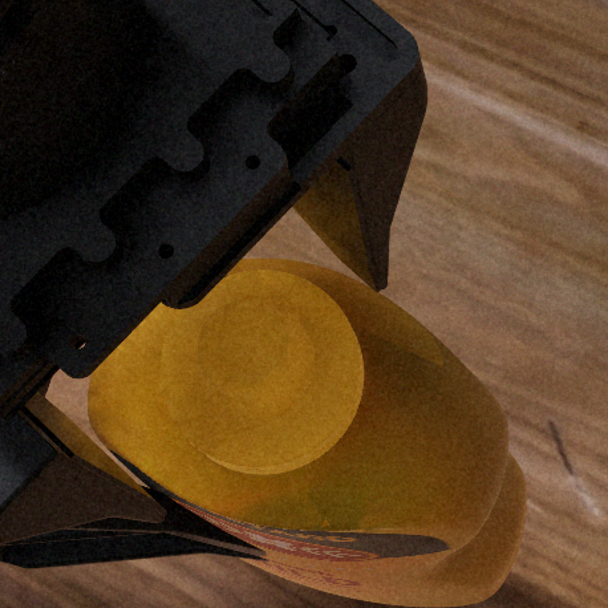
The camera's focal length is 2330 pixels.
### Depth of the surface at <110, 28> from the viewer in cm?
about 36.0 cm

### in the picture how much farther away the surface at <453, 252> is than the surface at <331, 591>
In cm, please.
about 15.0 cm

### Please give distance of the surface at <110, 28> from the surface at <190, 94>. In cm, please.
about 2.0 cm

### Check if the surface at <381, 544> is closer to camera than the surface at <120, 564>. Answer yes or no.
yes

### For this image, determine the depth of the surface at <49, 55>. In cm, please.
about 33.8 cm

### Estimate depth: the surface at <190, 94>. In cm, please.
about 37.3 cm

